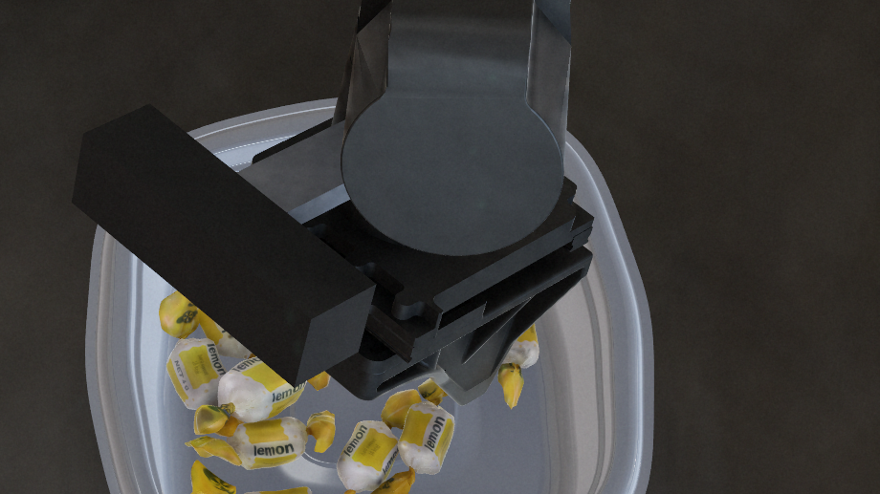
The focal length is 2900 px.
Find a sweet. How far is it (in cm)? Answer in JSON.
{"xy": [430, 432], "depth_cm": 94.7}
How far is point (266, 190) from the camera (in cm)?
79.5
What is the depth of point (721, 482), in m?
0.956
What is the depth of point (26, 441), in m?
0.965
